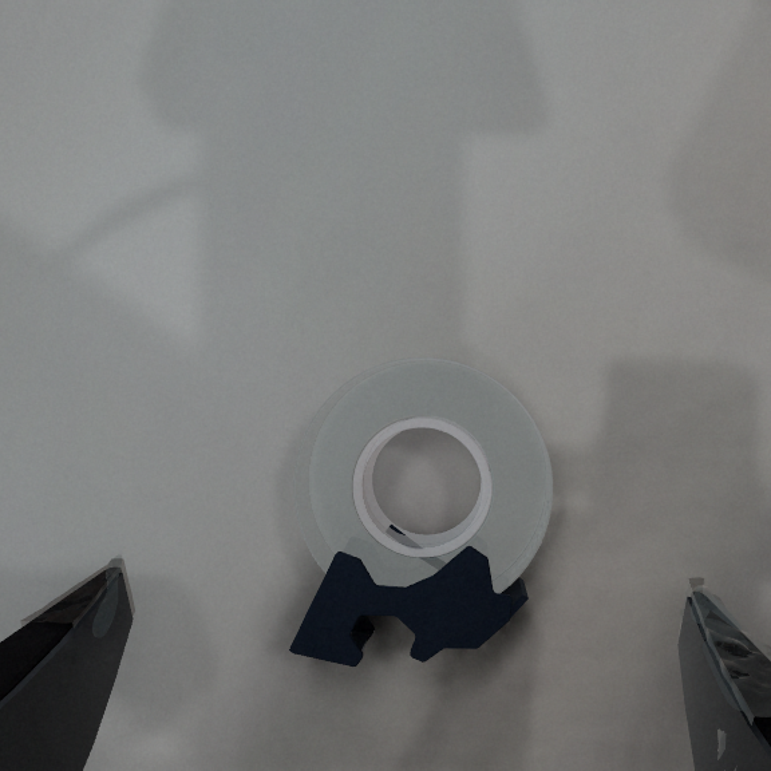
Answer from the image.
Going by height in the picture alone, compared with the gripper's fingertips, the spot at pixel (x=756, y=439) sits higher.
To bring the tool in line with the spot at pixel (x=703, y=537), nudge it right.
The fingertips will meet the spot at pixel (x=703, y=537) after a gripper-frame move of 0.057 m right, 0.017 m down and 0.039 m forward.
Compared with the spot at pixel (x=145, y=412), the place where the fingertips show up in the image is lower.
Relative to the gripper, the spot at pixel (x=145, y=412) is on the left.
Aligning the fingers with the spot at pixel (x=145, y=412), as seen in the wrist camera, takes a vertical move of 0.003 m up.
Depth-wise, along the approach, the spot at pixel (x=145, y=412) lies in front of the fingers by 0.049 m.
